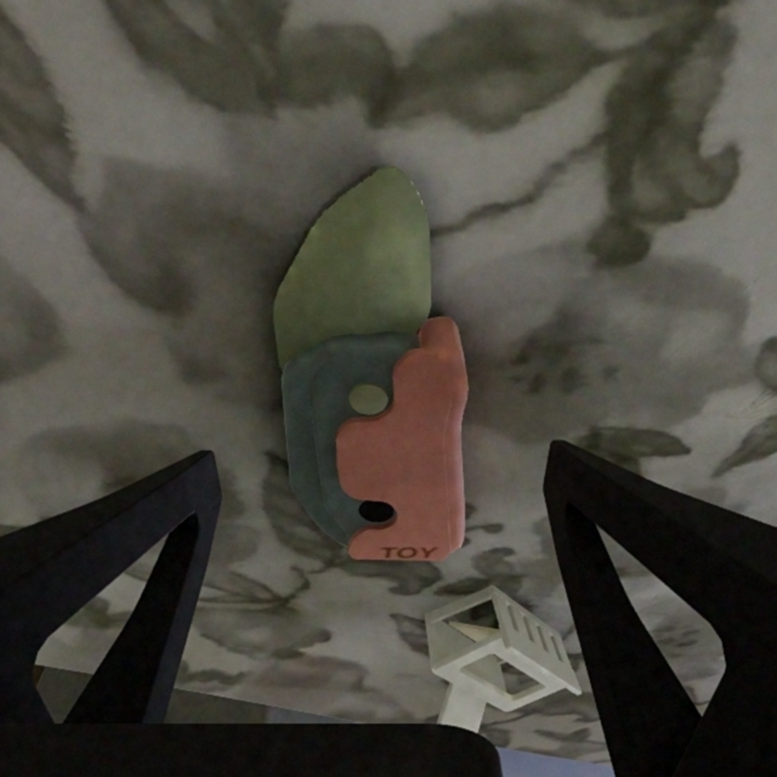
1. What distance is the pink green toy from the camera at? (Unit: mm) Reply in plain English.
Seen from the camera, the pink green toy lies at a depth of 114 millimeters.
2. How wide do my fingers need to spread to hold the pink green toy? (Unit: mm) Reply in plain English.
The pink green toy has a width of 41 millimeters.
